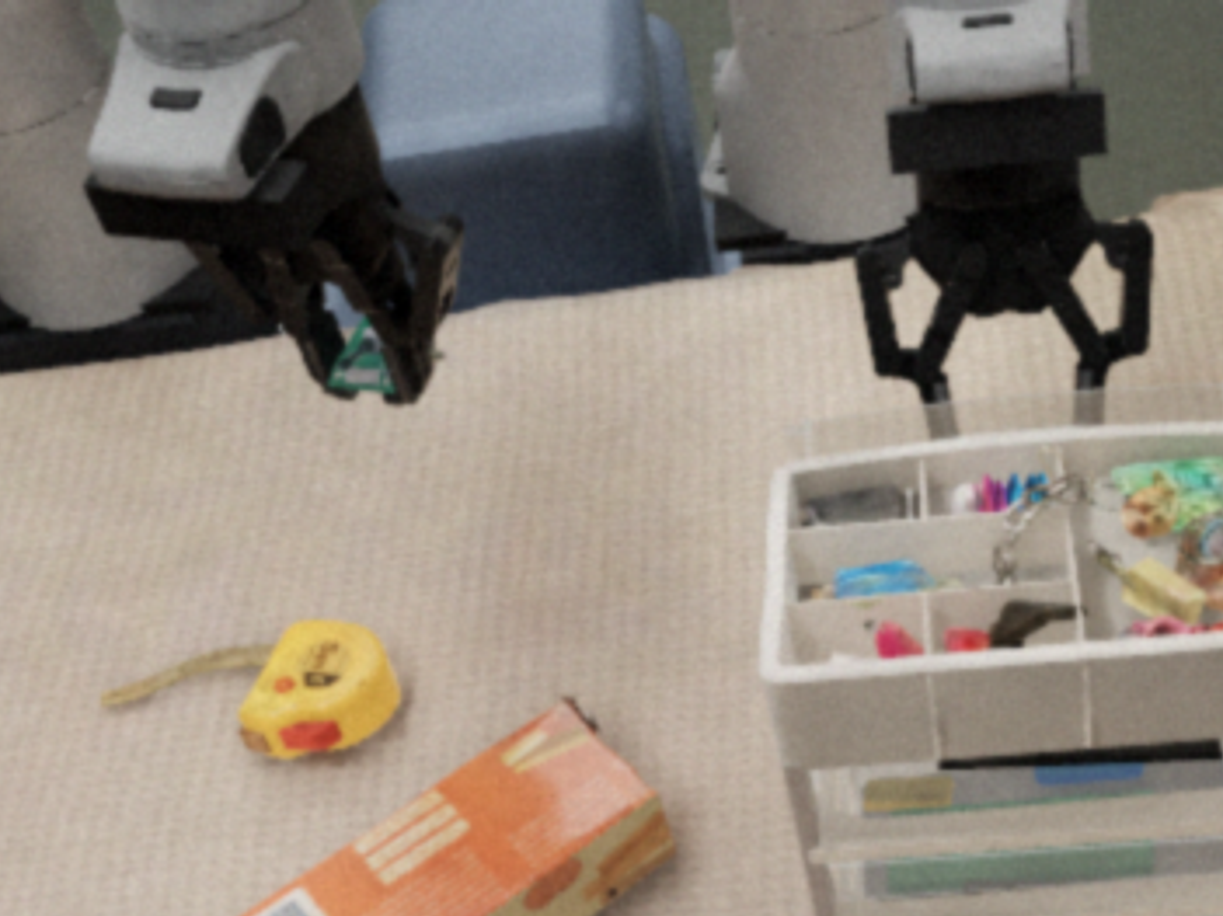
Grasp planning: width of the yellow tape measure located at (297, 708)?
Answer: 65 mm.
